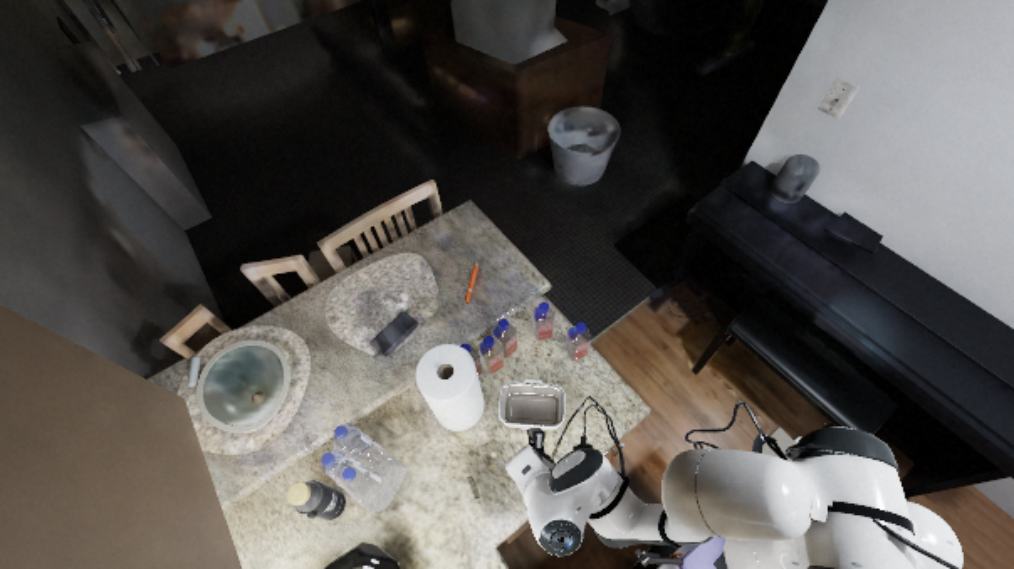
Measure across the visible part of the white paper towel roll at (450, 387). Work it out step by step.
Real span ≈ 13.8 cm
Edge pixels: (425, 396), (478, 378)
Span in the image = √((478 - 425)² + (396 - 378)²) = 56 px
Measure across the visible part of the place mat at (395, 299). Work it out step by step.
Real span ≈ 34.6 cm
Edge pixels: (334, 334), (434, 278)
Span in the image = √((434 - 334)² + (334 - 278)²) = 115 px
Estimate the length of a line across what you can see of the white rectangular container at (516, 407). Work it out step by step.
Real span ≈ 19.1 cm
Edge pixels: (498, 404), (564, 404)
Span in the image = 564 - 498 = 66 px
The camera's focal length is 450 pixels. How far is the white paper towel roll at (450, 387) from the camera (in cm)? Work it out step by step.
Depth = focal length · real span / span in the image = 450 · 13.8 / 56 = 110.9 cm
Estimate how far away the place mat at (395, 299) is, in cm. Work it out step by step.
Depth = focal length · real span / span in the image = 450 · 34.6 / 115 = 135.4 cm
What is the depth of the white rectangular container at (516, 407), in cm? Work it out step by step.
Depth = focal length · real span / span in the image = 450 · 19.1 / 66 = 130.2 cm
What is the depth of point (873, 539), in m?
0.504
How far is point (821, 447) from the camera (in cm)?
57.3
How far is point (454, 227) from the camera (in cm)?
159.3
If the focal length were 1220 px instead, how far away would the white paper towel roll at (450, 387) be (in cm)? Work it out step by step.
Depth = focal length · real span / span in the image = 1220 · 13.8 / 56 = 300.6 cm
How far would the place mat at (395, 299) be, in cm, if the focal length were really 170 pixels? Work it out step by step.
Depth = focal length · real span / span in the image = 170 · 34.6 / 115 = 51.1 cm
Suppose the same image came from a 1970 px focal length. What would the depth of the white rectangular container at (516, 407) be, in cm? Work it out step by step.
Depth = focal length · real span / span in the image = 1970 · 19.1 / 66 = 570.1 cm
